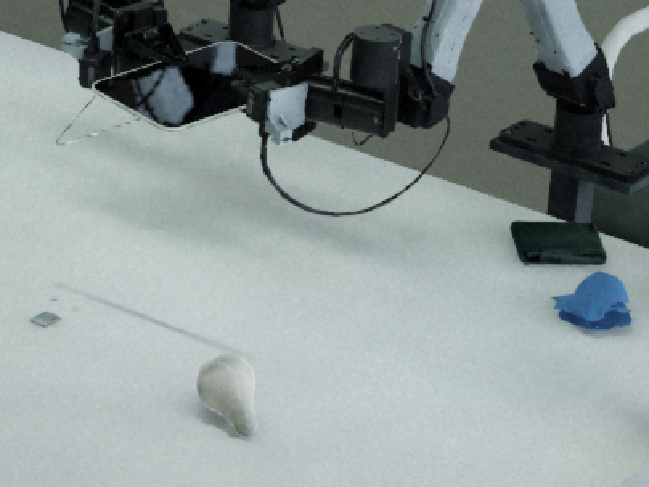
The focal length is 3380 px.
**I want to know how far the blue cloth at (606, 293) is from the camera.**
Approximately 4.0 m

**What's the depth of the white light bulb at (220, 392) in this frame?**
Approximately 3.6 m

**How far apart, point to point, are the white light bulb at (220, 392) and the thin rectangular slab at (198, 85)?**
Approximately 0.6 m

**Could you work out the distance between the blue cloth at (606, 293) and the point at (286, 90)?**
Approximately 0.4 m

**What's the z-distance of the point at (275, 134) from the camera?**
Approximately 4.0 m

